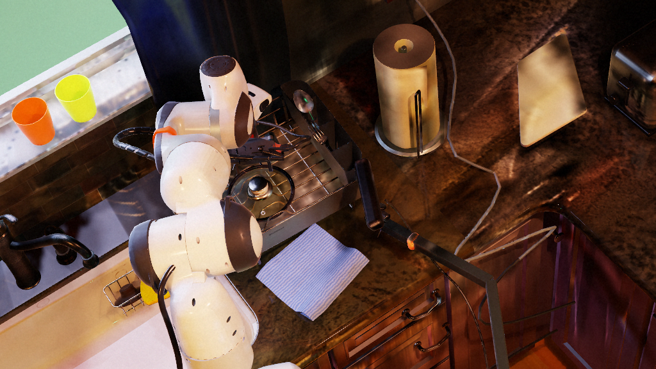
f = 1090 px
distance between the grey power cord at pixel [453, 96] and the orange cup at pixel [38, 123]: 3.1 ft.
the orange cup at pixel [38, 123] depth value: 7.5 ft.
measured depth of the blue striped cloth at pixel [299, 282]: 7.8 ft.
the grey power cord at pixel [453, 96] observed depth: 8.3 ft.
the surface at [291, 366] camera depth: 6.2 ft.
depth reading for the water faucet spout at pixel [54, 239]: 7.3 ft.
